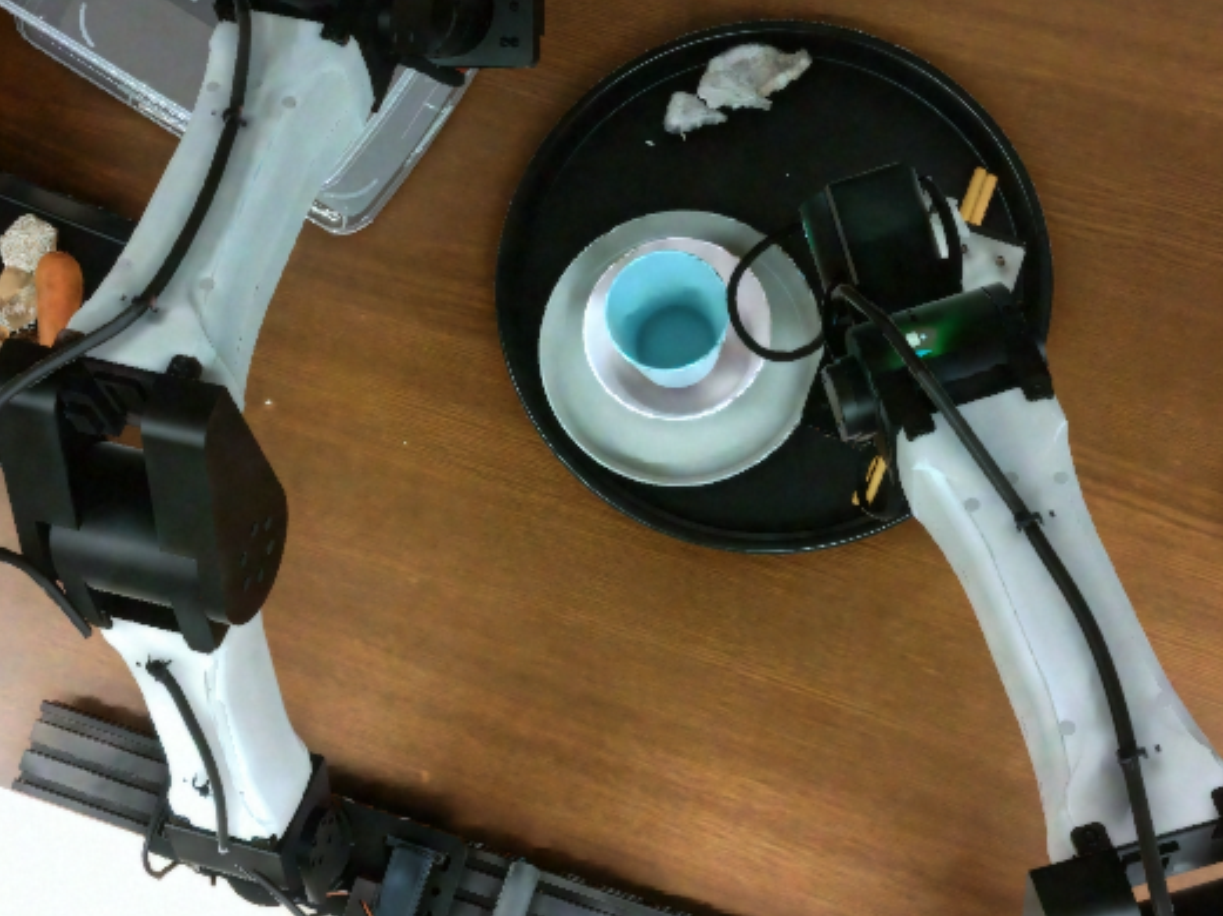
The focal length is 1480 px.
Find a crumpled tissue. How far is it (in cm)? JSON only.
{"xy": [757, 81], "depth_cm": 99.2}
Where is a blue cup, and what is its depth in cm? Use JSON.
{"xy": [660, 292], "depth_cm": 95.4}
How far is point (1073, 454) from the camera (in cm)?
94.7
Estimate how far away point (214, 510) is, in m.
0.571
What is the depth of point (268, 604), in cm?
98.9
